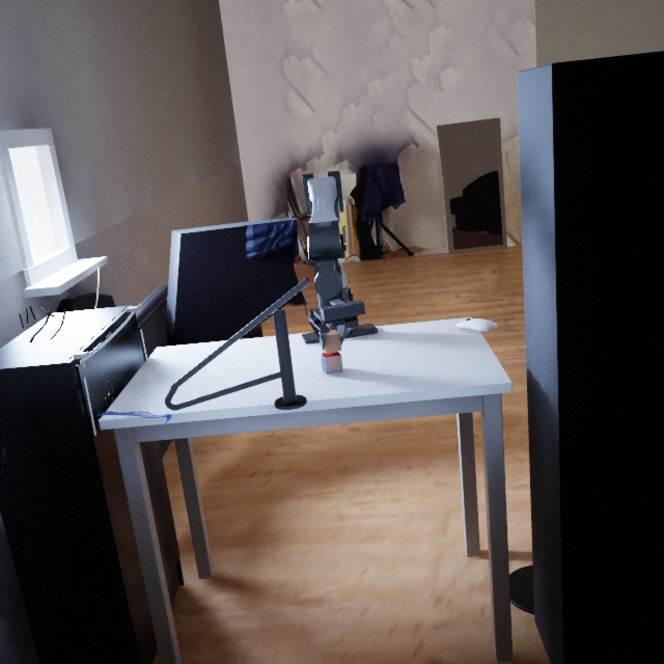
**From this vantage point, how far off is point (657, 78) (centimeters)?**
128

**What's the depth of point (109, 292) in this frame (centimeters)?**
277

**Assess if point (253, 344) is at a larger distance from the camera than point (630, 324). Reply YES or NO.**
YES

